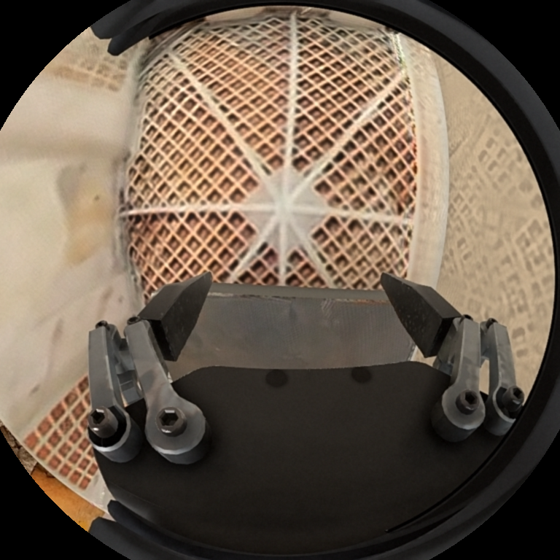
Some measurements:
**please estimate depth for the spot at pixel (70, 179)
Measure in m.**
Somewhere near 0.092 metres.

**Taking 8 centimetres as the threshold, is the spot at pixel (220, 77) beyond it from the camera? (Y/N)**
Y

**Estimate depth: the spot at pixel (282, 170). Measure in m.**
The spot at pixel (282, 170) sits about 0.148 metres away.

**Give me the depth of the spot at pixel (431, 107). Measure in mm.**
It's roughly 121 millimetres from the lens.

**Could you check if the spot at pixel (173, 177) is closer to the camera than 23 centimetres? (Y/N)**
Y

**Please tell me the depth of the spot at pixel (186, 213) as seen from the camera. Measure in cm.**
15.8 centimetres from the camera.

